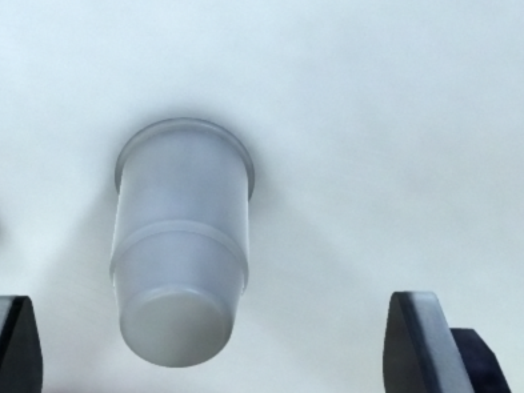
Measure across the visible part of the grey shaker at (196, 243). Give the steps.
True span ≈ 3.7 cm
Edges: (113, 238), (247, 246)
Apparent span = sqrt((247 - 113)^2 + (246 - 238)^2) = 134 px
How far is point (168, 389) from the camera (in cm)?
30.0
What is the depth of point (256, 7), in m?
0.220
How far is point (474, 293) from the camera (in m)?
0.278
